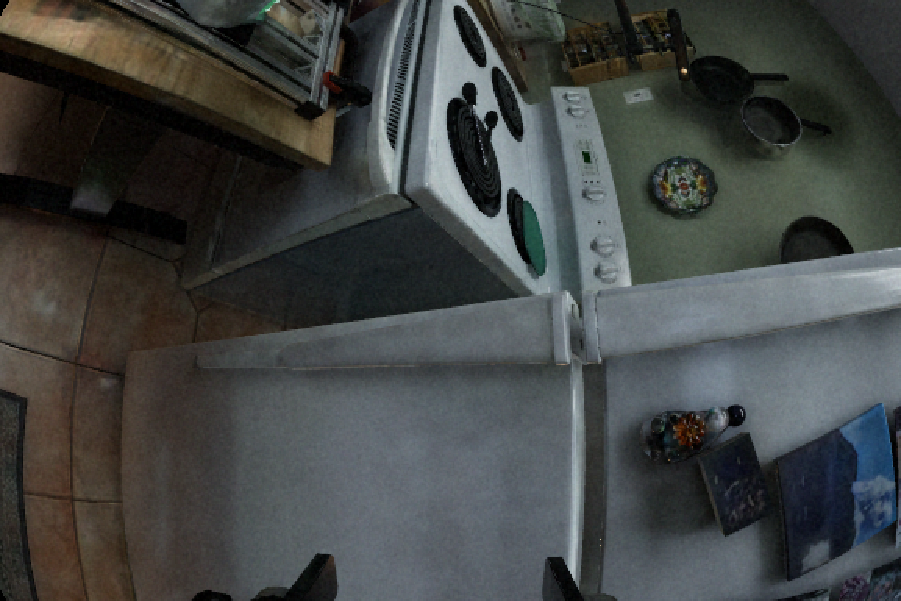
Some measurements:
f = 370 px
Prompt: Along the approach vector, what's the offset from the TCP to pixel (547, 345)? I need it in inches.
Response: 1.7 in

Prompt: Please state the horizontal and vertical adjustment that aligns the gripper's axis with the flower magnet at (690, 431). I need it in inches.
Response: right: 5.2 in; up: 1.9 in

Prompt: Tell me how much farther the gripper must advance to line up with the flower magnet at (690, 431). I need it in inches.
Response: 0.8 in

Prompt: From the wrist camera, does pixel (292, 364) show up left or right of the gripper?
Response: left

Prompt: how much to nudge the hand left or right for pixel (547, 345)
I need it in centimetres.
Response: right: 5.5 cm

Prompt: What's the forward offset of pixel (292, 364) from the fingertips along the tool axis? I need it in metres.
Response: 0.151 m

